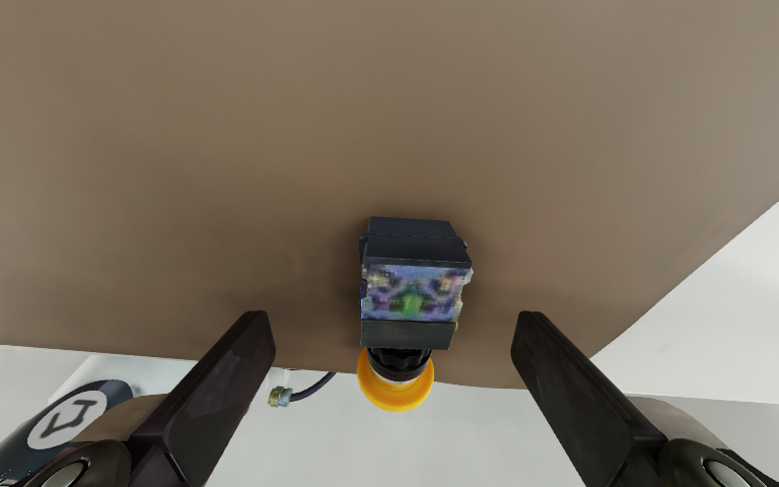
Of the spot at pixel (554, 298) and the spot at pixel (103, 308), the one closer to the gripper's fingertips is the spot at pixel (554, 298).
The remaining forward travel before the fingers are even with the spot at pixel (577, 190) is 0.7 centimeters.
Measured in the wrist cam image, the spot at pixel (577, 190)'s vertical distance from the end effector's aim line is 4.7 centimeters up.
Horizontally, the spot at pixel (577, 190) is offset from the gripper to the right.
